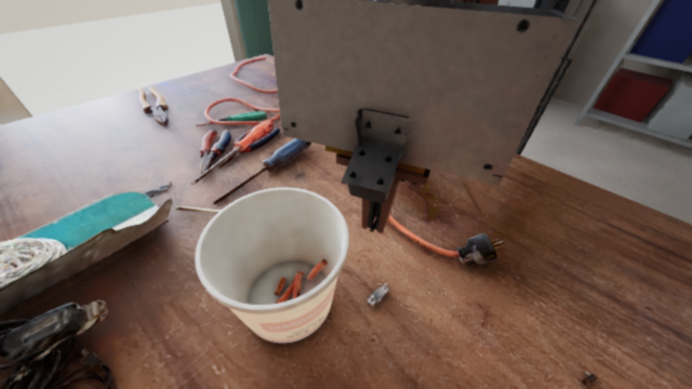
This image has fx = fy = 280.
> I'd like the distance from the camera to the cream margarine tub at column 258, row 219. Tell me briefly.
Estimated at 0.318 meters.
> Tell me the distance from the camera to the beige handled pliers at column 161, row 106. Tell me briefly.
Somewhere near 0.656 meters.
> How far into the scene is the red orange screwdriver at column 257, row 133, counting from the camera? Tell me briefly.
Estimated at 0.566 meters.
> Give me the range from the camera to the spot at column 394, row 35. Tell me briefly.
0.138 meters or so.
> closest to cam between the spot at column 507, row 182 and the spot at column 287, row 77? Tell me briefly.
The spot at column 287, row 77.
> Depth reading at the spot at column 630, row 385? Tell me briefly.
Looks like 0.283 meters.
